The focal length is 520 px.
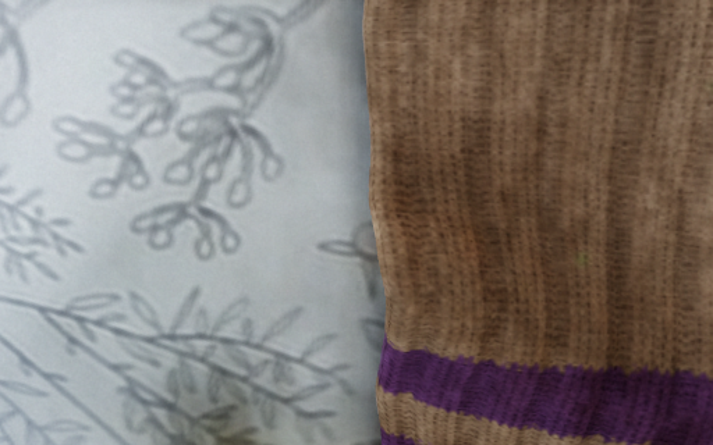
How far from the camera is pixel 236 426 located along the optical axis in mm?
90

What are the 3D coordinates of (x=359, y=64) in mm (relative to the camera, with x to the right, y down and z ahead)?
(0, -22, 72)

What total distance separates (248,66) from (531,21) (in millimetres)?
37

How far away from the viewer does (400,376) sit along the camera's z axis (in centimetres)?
7.4

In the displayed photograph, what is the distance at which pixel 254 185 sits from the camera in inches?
3.05

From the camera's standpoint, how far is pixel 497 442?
7.6 centimetres

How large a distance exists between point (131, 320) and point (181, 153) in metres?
0.029

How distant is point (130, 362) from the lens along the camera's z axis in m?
0.087

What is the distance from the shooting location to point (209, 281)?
82mm

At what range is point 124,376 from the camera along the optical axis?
88mm

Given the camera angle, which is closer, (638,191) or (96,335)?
(638,191)

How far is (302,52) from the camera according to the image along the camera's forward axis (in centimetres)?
7.2

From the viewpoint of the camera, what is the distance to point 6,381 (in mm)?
89

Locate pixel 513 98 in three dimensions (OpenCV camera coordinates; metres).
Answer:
(0.019, -0.015, 0.063)

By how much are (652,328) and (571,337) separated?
1.1cm

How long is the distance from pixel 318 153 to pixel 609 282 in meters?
0.043

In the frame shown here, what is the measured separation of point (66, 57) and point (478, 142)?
5.8cm

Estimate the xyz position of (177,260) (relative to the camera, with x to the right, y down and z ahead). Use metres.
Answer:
(-0.028, 0.006, 0.081)

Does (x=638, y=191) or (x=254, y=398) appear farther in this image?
(x=254, y=398)
